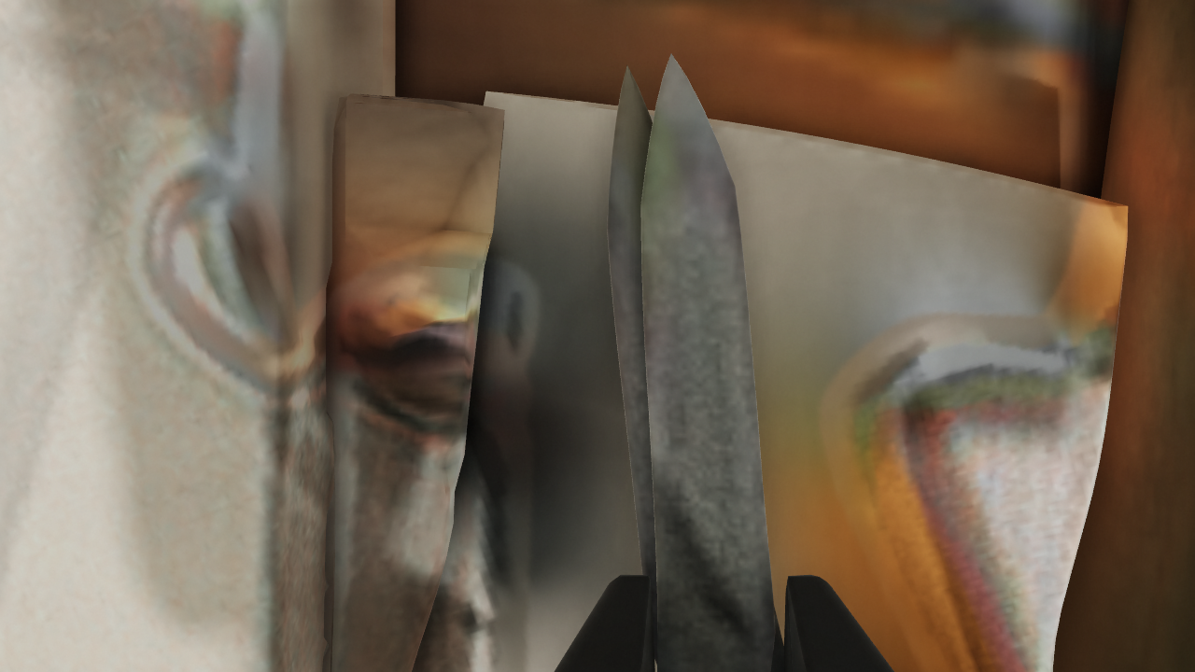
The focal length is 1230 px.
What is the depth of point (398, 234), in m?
0.14
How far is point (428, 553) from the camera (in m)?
0.15
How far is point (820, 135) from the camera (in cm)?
16.8
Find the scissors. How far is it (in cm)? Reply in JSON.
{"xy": [702, 472], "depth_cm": 10.4}
